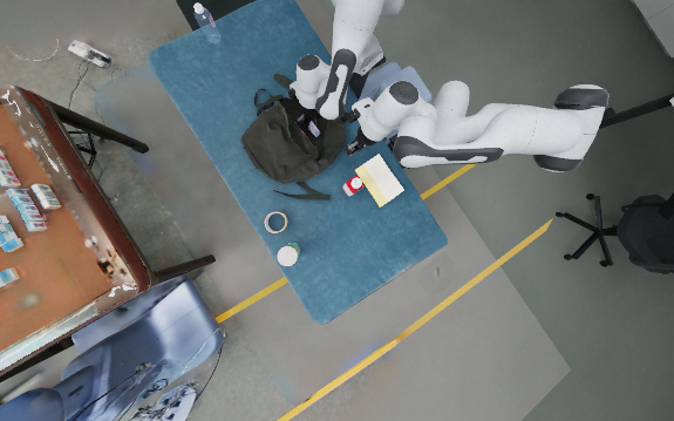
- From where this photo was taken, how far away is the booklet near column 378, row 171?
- 113.8 centimetres
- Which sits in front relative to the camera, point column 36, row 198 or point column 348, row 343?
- point column 36, row 198
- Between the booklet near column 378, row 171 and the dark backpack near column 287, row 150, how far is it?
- 41.8 centimetres
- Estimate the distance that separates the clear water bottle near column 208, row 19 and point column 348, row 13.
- 72.8 centimetres
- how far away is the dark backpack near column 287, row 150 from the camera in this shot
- 108.4 centimetres
